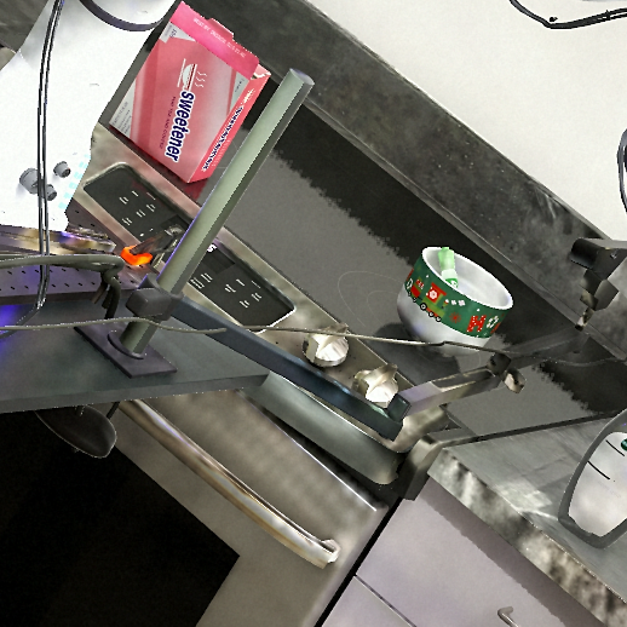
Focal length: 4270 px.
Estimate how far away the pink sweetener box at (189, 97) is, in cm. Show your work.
Actual span ≈ 18.1 cm
Opposite edges: (154, 158), (229, 30)
Span in the image = √((229 − 154)² + (158 − 30)²) = 148 px
Distance from the camera = focal length × actual span / span in the image = 4270 × 18.1 / 148 = 522.2 cm
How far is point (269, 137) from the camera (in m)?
4.366
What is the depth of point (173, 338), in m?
4.580
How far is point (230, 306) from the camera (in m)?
4.866
